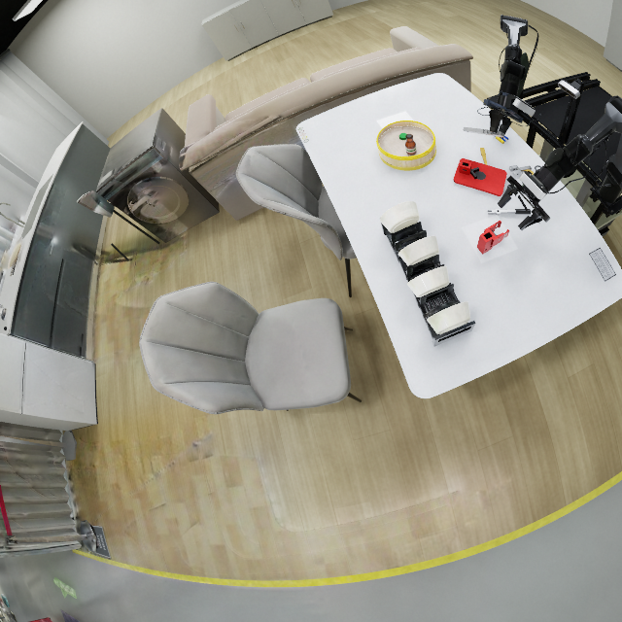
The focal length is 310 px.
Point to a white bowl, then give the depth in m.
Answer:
(452,322), 0.674 m

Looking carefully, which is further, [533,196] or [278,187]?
[278,187]

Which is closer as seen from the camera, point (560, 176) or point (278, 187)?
point (560, 176)

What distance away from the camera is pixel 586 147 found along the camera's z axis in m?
0.479

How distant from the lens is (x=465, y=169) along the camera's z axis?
86.9cm

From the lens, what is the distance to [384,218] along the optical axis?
0.804 meters

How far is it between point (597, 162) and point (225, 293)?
157.1 centimetres

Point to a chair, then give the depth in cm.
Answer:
(220, 343), 116.4 cm

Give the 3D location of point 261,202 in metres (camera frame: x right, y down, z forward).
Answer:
(-0.162, -0.357, 0.978)

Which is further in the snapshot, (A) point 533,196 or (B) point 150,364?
(B) point 150,364

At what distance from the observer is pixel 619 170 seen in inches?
21.64

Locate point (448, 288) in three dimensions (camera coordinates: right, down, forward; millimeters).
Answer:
(351, -58, 743)

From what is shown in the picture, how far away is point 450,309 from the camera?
67.3 cm

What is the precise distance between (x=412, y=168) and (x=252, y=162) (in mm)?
587

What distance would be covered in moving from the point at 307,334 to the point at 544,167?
0.985m

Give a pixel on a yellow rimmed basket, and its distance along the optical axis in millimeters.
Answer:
[429,154], 908 millimeters

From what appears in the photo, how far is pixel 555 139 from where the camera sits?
2.792 ft

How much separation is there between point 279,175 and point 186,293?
1.928 feet

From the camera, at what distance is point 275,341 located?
123.9cm

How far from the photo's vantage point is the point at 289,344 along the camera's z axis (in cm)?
121.5
